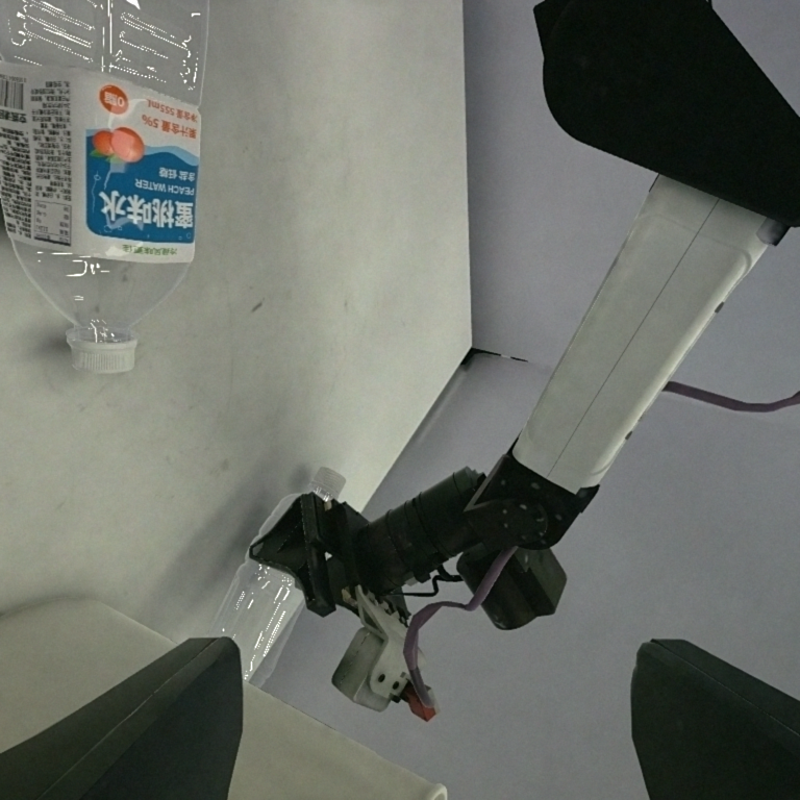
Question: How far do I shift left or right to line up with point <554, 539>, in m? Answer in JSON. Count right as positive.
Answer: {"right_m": 0.096}

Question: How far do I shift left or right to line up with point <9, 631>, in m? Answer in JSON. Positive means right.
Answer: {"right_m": -0.214}

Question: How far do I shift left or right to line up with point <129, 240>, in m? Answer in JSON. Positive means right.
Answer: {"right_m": -0.123}

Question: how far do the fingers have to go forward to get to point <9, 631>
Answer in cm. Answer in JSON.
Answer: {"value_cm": 22.7}

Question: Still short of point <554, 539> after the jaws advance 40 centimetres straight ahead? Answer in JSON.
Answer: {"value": false}

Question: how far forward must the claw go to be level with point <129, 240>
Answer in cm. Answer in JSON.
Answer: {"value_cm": 15.6}

